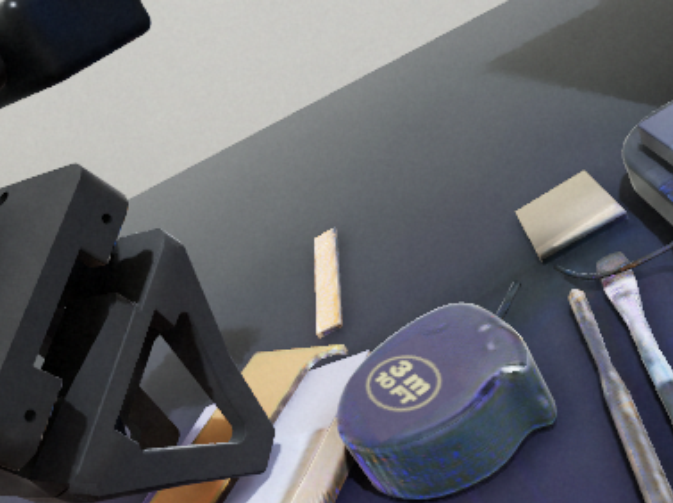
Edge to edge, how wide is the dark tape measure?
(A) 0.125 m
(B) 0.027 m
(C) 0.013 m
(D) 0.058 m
(D)
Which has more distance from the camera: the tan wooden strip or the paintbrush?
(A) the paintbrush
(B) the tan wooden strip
(B)
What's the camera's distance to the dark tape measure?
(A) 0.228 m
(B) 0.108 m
(A)
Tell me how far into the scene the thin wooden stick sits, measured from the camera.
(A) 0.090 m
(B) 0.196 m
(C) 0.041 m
(B)
